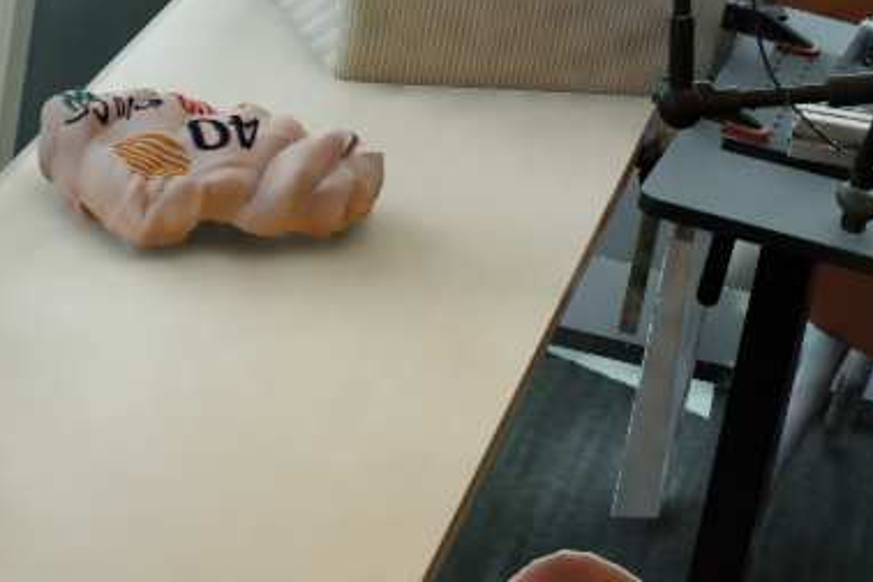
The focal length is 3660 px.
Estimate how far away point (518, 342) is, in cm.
277.5
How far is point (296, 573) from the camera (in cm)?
235.9
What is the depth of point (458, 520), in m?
2.505
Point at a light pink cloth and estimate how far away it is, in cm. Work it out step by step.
Location: (88, 144)
Edges: (39, 167), (383, 167)
Apparent size = 383 - 39 = 344 px
Real size ≈ 27.1 cm
Depth = focal length × real size / apparent size = 3660 × 27.1 / 344 = 288.3 cm
